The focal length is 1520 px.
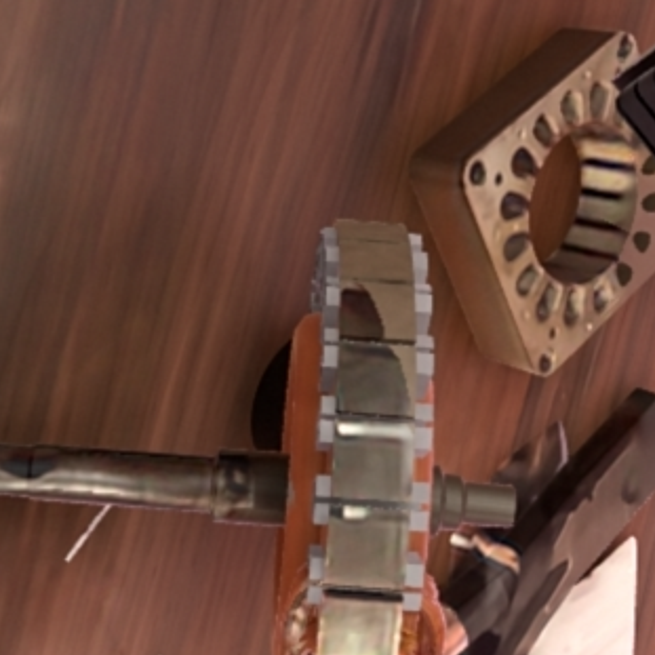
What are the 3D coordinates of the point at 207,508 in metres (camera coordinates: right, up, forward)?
(-0.026, -0.040, 0.333)

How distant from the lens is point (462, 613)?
0.45 metres

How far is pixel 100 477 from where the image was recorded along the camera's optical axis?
1.081 ft

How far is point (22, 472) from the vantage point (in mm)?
329

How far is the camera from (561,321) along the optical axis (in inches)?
17.21

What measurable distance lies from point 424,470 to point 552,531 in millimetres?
180

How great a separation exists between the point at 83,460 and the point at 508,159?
0.488ft

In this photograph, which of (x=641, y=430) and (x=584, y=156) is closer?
(x=584, y=156)

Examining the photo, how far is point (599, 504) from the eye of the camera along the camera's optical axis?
48.4cm

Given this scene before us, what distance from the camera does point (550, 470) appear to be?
482mm

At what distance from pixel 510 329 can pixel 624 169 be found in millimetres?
62

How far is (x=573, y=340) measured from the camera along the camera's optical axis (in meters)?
0.44

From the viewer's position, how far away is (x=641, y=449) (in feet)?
1.62

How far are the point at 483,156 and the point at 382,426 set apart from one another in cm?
14.1

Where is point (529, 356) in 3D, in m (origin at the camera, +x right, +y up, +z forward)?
(0.057, -0.008, 0.432)

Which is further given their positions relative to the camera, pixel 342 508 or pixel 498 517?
pixel 498 517

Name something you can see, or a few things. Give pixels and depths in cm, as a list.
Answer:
- pliers (550, 550): 47.3 cm
- motor rotor (354, 371): 28.5 cm
- square stator core (554, 87): 41.5 cm

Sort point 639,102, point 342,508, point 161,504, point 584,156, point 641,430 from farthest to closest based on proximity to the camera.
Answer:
point 641,430 > point 584,156 > point 161,504 > point 342,508 > point 639,102
